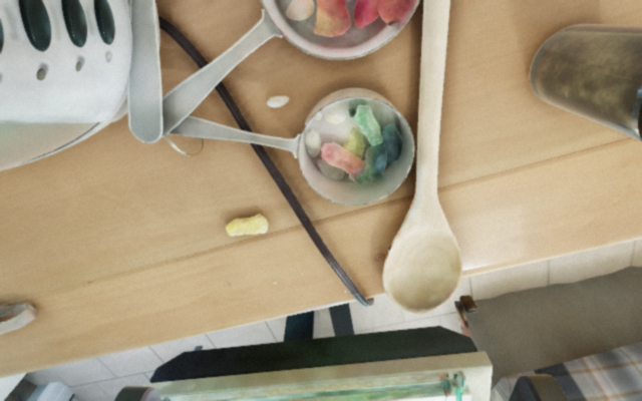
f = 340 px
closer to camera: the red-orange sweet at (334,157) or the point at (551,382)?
The point at (551,382)
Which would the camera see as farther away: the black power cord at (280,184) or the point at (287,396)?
The point at (287,396)
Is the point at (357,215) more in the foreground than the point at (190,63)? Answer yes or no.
No
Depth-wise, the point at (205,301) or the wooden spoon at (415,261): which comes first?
The wooden spoon at (415,261)
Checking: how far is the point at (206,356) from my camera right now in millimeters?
About 635 millimetres
